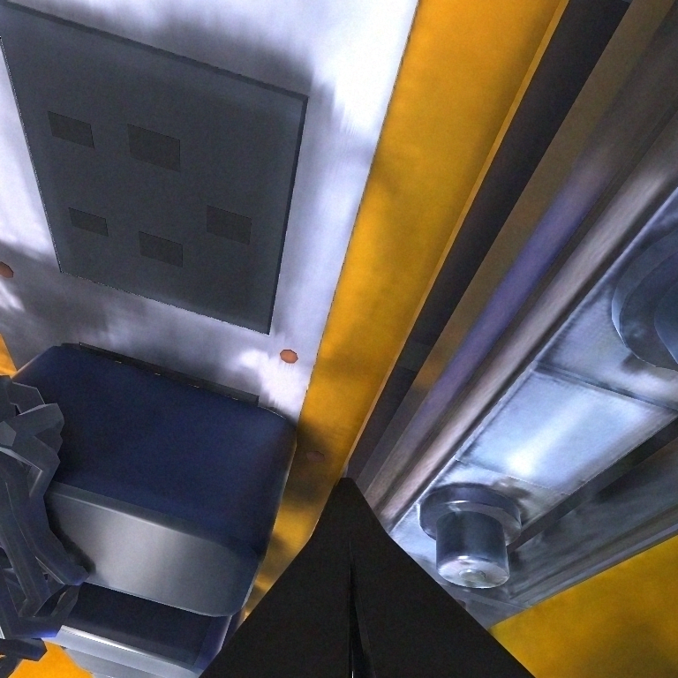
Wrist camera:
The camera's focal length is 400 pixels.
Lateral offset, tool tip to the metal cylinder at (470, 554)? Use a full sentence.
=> The left/right gap between the gripper fingers and the metal cylinder at (470, 554) measures 102 mm to the right.
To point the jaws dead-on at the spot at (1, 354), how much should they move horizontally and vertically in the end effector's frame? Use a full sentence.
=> Centering the claw on the spot at (1, 354) means moving it 95 mm to the left and 39 mm up.
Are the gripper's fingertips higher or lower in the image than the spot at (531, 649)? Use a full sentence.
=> The gripper's fingertips are higher in the image.
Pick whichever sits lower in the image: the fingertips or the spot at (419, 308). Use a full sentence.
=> In the image, the fingertips appear lower than the spot at (419, 308).
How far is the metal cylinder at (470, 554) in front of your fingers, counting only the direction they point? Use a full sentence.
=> Ignoring sideways offset, the metal cylinder at (470, 554) is ahead of the fingertips along the gripper's axis by 131 mm.
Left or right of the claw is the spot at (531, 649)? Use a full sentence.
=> Relative to the end effector, the spot at (531, 649) falls on the right.
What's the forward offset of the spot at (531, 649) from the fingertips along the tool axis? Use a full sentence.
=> For the fingertips to be even with the spot at (531, 649), the arm must advance 60 mm.
